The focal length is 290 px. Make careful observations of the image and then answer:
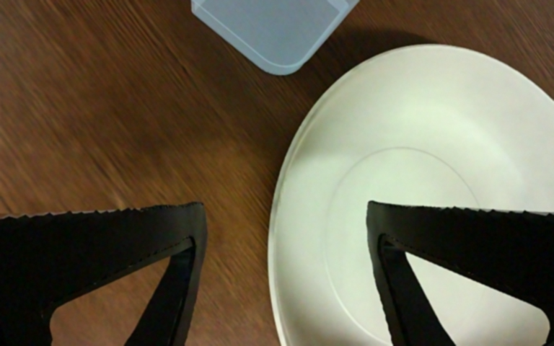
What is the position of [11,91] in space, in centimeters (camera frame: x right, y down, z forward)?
(-12.4, -3.8, 13.6)

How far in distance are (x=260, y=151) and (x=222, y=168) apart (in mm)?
23

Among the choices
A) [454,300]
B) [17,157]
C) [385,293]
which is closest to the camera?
[385,293]

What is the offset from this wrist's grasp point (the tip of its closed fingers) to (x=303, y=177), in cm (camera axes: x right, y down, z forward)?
(1.2, -1.3, 6.5)

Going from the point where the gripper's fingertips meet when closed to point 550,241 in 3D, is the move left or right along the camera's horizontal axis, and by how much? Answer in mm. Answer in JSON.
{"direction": "right", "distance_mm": 25}

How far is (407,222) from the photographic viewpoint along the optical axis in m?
0.060

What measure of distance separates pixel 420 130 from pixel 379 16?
0.280ft

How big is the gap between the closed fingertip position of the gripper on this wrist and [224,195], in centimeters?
6.9

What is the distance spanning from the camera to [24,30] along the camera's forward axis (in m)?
0.141

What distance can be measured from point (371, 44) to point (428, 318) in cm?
18.0

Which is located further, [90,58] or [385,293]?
[90,58]

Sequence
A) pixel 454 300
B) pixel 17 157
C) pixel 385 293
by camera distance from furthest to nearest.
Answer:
pixel 454 300 > pixel 17 157 > pixel 385 293

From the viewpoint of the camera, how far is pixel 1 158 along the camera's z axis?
0.427 ft

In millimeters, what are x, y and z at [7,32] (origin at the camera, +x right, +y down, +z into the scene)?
(-129, -68, 139)

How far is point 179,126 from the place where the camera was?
153mm

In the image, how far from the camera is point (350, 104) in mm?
162

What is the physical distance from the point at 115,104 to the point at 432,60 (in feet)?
0.544

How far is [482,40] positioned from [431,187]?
135mm

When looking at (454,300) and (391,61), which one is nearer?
(391,61)

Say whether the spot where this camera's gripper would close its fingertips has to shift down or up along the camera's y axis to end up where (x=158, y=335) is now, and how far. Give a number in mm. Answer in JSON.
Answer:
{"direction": "down", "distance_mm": 19}

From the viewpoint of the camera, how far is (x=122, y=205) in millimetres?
140

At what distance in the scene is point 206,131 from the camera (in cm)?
15.7

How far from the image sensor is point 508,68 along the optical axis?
0.157 metres

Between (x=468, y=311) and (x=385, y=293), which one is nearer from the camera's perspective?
(x=385, y=293)

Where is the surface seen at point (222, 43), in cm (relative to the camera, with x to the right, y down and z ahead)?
(-3.1, -7.5, 16.8)

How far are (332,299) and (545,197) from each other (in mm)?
153

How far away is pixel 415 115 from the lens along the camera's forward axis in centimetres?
18.5
